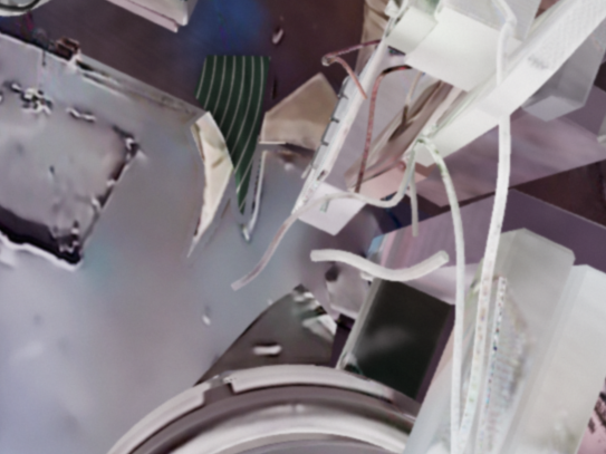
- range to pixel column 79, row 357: 78 centimeters
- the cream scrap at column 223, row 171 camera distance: 80 centimeters
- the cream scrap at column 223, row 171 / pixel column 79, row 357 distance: 23 centimeters
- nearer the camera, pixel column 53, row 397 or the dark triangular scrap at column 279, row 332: the dark triangular scrap at column 279, row 332
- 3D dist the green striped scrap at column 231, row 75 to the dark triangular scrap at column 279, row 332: 29 centimeters
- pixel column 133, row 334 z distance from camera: 79 centimeters
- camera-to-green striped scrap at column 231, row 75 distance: 81 centimeters
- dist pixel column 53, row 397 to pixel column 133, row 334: 9 centimeters
